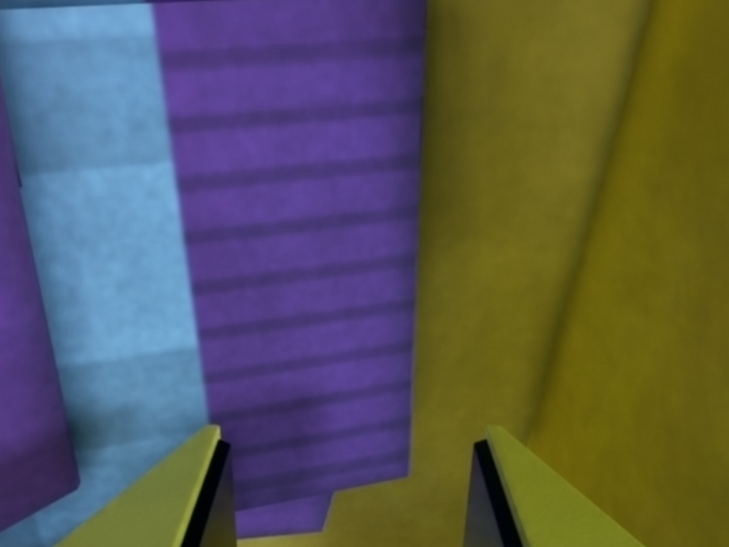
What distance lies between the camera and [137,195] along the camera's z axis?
7.8 cm

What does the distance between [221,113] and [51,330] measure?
0.035 metres

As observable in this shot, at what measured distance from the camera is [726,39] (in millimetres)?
88

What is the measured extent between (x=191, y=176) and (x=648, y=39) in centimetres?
7.2

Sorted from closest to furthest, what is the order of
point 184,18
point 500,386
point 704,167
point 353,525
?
point 184,18 → point 704,167 → point 500,386 → point 353,525

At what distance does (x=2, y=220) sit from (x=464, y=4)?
66 mm

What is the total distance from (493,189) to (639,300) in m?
0.031

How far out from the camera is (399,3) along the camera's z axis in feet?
0.260

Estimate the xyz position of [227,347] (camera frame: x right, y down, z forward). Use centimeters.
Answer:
(-1.9, 1.0, 9.0)

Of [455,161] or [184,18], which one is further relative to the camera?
[455,161]

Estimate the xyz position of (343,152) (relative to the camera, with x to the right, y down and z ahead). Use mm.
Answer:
(-3, -15, 83)

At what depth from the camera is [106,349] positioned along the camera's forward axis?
0.085m

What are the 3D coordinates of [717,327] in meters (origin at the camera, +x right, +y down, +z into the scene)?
(0.050, 0.008, 0.097)

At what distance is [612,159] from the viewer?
0.379 feet

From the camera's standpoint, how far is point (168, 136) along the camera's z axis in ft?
0.250

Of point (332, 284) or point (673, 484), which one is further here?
point (673, 484)

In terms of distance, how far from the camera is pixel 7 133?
0.221ft

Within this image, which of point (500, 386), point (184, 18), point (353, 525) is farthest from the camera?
point (353, 525)

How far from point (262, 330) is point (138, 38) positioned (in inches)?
1.57

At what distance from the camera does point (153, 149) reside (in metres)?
0.076

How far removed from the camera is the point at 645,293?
0.366 feet

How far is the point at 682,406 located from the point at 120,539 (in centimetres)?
8.6
